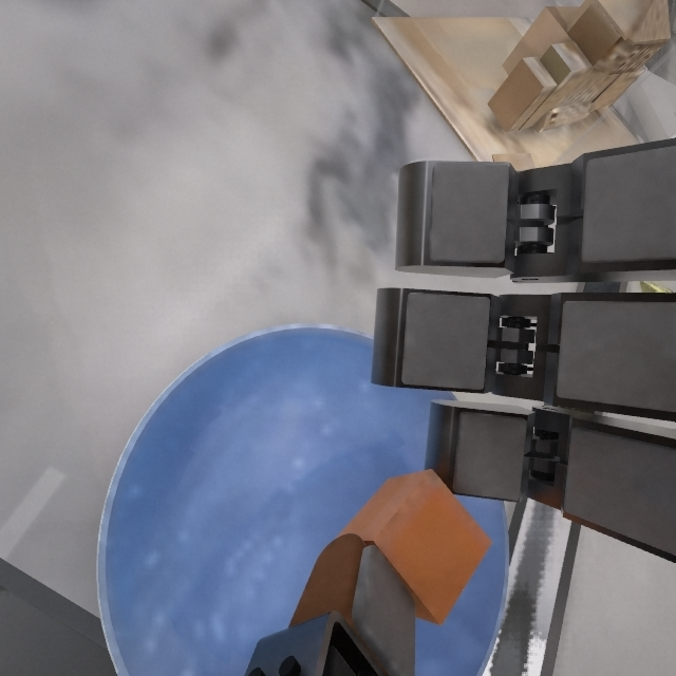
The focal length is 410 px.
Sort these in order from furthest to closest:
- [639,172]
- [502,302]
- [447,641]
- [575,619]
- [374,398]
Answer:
[575,619]
[374,398]
[447,641]
[502,302]
[639,172]

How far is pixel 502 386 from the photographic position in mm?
126

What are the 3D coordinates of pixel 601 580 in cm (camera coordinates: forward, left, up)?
(26.0, -16.6, -15.3)

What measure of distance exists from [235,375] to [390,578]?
103 millimetres

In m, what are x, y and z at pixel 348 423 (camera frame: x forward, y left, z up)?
(0.219, -0.005, -0.045)

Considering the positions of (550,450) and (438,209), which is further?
(550,450)

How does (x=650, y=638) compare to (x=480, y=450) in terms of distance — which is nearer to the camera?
(x=480, y=450)

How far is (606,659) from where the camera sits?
240 millimetres

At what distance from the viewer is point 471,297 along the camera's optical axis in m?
0.115

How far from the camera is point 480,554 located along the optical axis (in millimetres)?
122

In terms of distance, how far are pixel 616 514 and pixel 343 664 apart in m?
0.084

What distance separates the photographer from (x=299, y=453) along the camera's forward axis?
8.51 inches

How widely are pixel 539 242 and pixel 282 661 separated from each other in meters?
0.122

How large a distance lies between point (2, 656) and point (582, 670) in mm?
285

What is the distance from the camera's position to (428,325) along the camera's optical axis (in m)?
0.116

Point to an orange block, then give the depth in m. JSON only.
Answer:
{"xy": [445, 531], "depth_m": 0.121}

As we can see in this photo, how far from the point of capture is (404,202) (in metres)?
0.117

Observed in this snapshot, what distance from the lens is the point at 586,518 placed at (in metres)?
0.120
